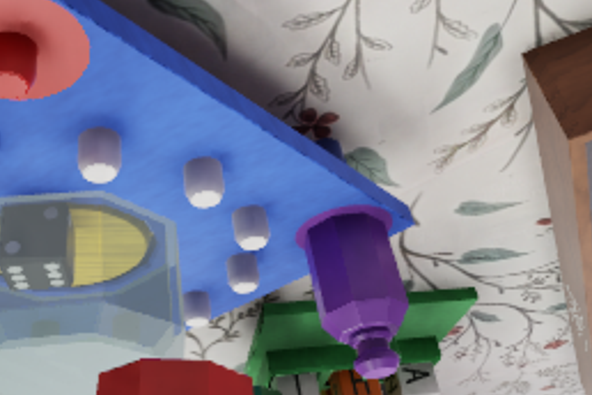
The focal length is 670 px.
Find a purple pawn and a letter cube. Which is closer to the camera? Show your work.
Purple pawn: at (363, 269), depth ≈ 17.2 cm
Letter cube: at (414, 389), depth ≈ 32.7 cm
Depths: 17.2 < 32.7
Answer: purple pawn
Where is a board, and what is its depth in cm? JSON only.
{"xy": [8, 221], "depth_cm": 15.4}
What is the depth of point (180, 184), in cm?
16.2
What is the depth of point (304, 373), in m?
0.326
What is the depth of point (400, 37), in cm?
17.3
